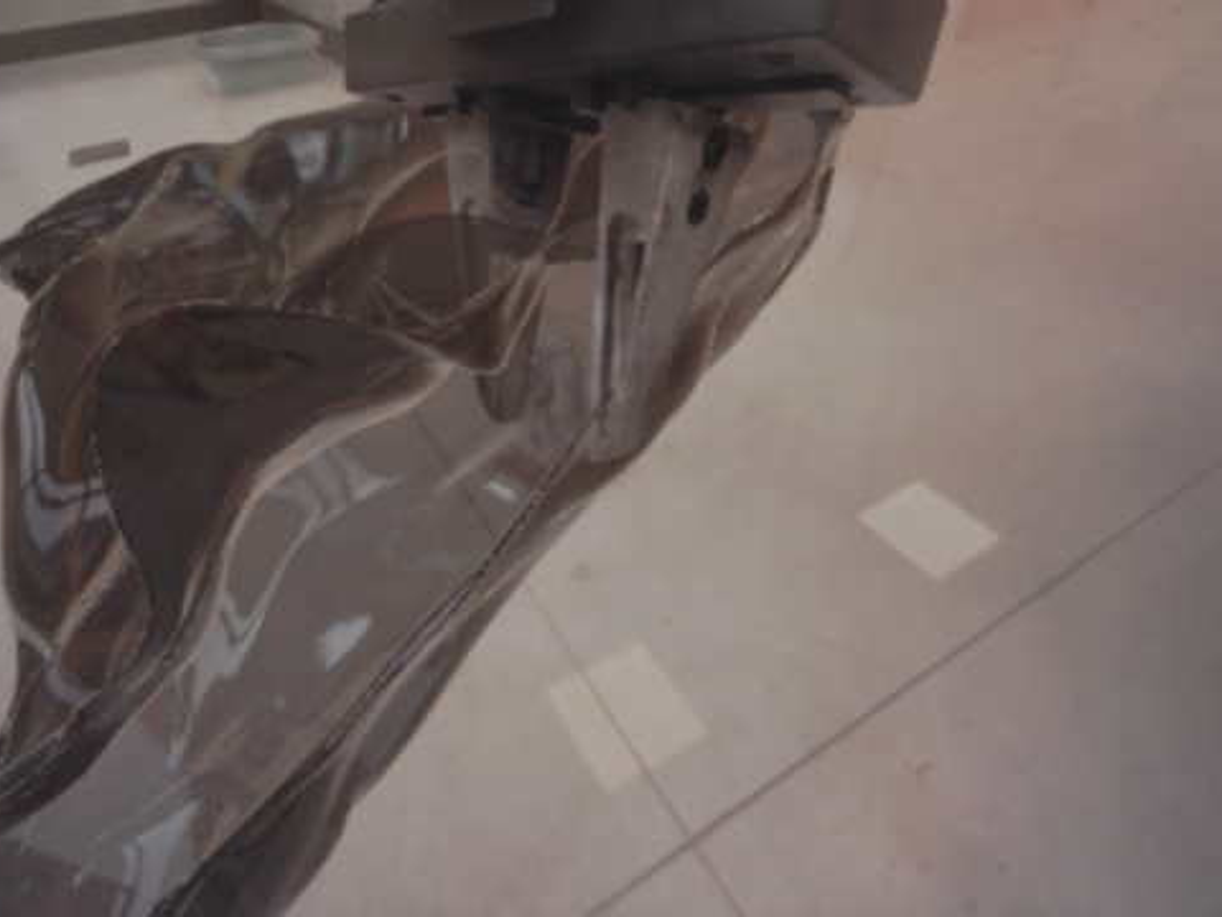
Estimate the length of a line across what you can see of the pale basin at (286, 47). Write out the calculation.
Real size ≈ 28.6 cm
Opposite edges: (203, 66), (315, 50)
Size in pixels = √((315 - 203)² + (66 - 50)²) = 113 px
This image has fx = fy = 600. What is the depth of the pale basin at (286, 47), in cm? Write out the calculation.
Distance from the camera = focal length × real size / size in pixels = 600 × 28.6 / 113 = 151.9 cm
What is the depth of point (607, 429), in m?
0.13
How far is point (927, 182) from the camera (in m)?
0.86
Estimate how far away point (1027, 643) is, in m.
0.37
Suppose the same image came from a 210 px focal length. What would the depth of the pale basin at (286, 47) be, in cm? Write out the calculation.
Distance from the camera = focal length × real size / size in pixels = 210 × 28.6 / 113 = 53.2 cm
